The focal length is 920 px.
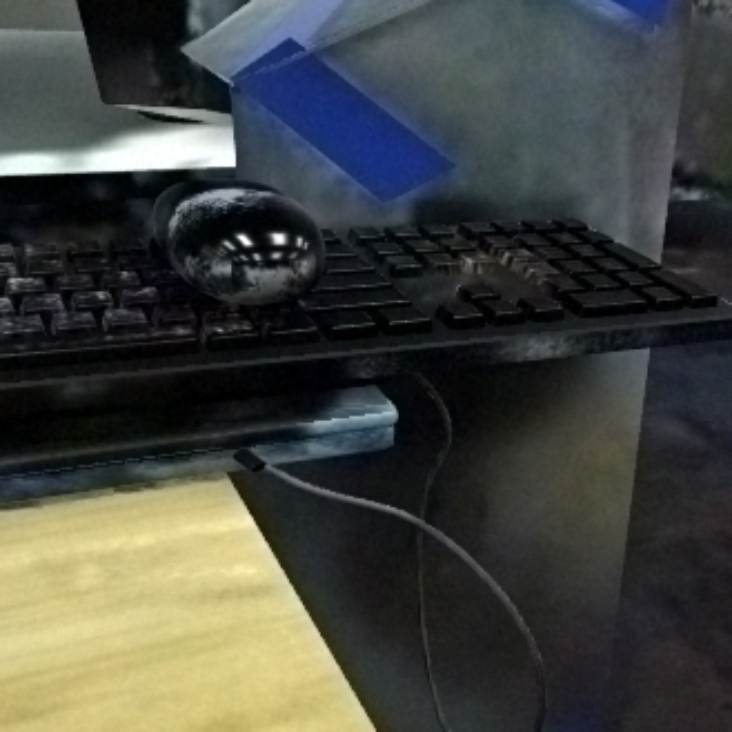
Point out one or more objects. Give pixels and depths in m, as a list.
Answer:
- dark flat box [332,419]: 0.344 m
- mouse [216,234]: 0.333 m
- keyboard [65,319]: 0.333 m

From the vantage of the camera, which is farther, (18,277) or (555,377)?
(555,377)

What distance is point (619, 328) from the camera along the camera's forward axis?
1.278 ft

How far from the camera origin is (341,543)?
0.720 meters

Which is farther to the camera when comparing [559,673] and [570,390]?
[559,673]

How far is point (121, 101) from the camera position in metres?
0.698

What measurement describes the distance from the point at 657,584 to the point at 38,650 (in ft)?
4.861

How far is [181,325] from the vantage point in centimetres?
33.7

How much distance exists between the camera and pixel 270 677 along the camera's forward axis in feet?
0.818

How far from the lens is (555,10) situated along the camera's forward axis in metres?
0.677

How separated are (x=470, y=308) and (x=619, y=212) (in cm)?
41.6

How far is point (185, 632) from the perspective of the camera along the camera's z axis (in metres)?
0.261

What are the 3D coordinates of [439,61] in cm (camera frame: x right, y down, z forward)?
(5.0, -21.0, 64.8)

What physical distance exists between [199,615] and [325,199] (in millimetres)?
416

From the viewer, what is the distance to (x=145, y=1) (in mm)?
675

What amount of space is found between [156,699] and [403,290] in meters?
0.217

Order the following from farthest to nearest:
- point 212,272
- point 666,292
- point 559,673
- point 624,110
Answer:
point 559,673, point 624,110, point 666,292, point 212,272

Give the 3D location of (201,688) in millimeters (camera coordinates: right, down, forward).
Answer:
(-44, 86, 243)
